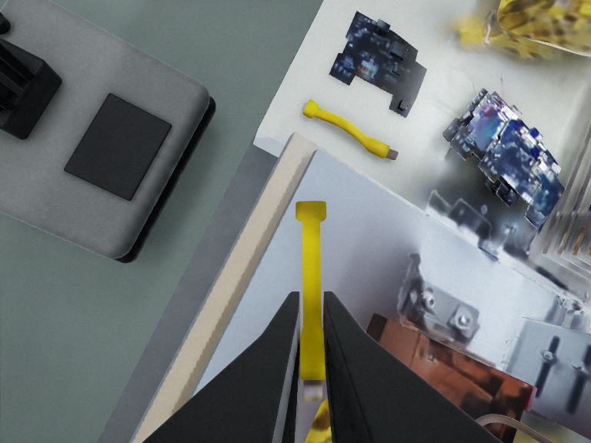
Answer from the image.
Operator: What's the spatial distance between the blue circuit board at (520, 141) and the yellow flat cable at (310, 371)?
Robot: 20.7 centimetres
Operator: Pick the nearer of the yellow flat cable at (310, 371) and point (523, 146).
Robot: the yellow flat cable at (310, 371)
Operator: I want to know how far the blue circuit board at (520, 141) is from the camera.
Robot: 22.4 centimetres
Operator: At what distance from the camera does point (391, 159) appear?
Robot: 22.3 centimetres
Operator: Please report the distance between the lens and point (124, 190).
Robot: 75.5 centimetres
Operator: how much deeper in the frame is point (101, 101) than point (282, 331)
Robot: 68.2 centimetres
